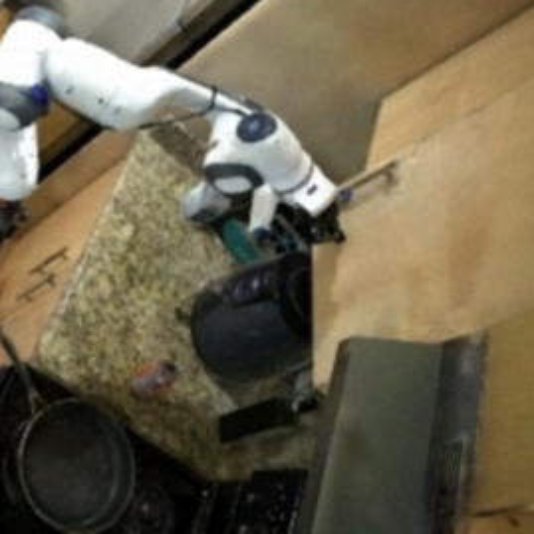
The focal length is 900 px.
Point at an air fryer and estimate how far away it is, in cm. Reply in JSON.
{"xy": [211, 292], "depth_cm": 219.8}
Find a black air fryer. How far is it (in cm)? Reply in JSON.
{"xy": [265, 296], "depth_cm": 211.8}
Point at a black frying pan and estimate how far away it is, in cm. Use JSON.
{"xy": [78, 447], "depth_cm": 192.9}
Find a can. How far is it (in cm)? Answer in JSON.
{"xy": [161, 376], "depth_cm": 206.2}
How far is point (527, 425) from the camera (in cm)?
121.5
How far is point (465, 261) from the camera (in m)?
1.478
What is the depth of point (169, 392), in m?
2.214
